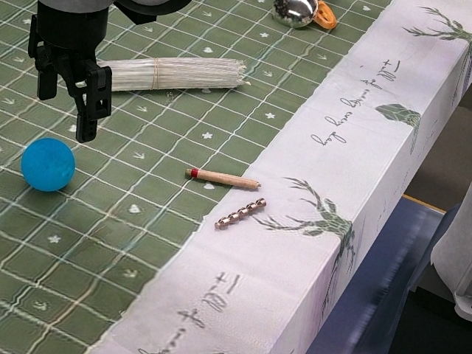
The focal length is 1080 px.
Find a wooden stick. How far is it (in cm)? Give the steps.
Position in the image: (248, 183)
Edge pixels: (185, 170), (261, 186)
Size in pixels = sqrt((261 - 185)^2 + (186 - 170)^2) = 78 px
Real size: about 9.6 cm
Depth = focal length * real size / size in pixels = 1080 * 9.6 / 78 = 132.9 cm
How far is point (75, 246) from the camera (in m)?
1.215
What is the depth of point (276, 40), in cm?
164.7
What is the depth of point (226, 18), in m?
1.677
